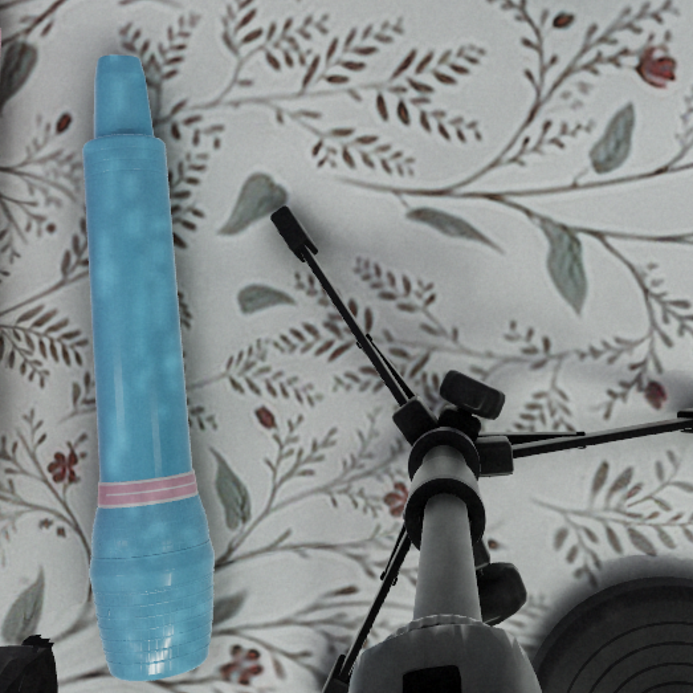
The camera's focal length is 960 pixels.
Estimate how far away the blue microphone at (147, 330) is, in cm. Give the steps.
True size ≈ 22.7 cm
Edge pixels: (143, 71), (153, 679)
Size in pixels = sqrt((153 - 143)^2 + (679 - 71)^2) = 608 px
Depth = focal length * true size / size in pixels = 960 * 22.7 / 608 = 35.8 cm
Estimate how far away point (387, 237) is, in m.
0.392
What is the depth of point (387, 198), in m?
0.393
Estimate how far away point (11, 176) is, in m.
0.405
